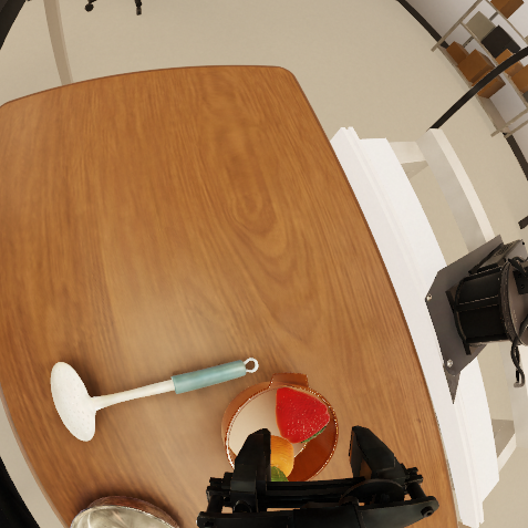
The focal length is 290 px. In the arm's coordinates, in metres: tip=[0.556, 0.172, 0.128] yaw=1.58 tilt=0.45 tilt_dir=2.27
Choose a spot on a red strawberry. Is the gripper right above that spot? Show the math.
Red strawberry: pixel (293, 407)
Where the gripper would land: (288, 429)
Error right in the image ≈ 0.005 m
Error up in the image ≈ 0.015 m
Image right, in the arm's axes = (cos(yaw), sin(yaw)) = (cos(1.58), sin(1.58)) = (-0.009, 1.000)
Image up, in the arm's axes = (-sin(yaw), cos(yaw)) = (-1.000, -0.009)
Move = error right * image right + error up * image up = 0.005 * (-0.009, 1.000) + 0.015 * (-1.000, -0.009) = (-0.015, 0.005) m
New position = tip + move = (0.556, 0.172) + (-0.015, 0.005) = (0.541, 0.177) m
Length of the move = sqrt((-0.015)^2 + 0.005^2) = 0.016 m
Lined up (within 0.02 m)? 0.016 < 0.02, so yes
